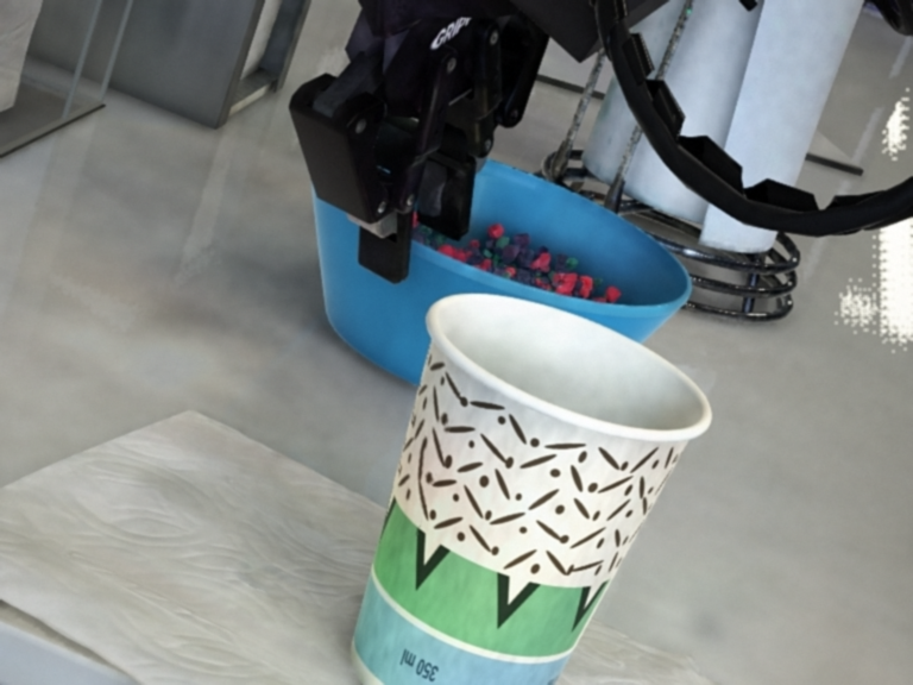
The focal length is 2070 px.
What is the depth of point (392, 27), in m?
0.727
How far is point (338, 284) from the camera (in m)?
0.878
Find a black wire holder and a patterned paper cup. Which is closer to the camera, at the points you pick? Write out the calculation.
Black wire holder: pixel (742, 258), depth ~ 123.7 cm
Patterned paper cup: pixel (526, 500), depth ~ 58.4 cm
Comparison: 58.4 < 123.7
Closer: patterned paper cup
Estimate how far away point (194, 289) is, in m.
0.889
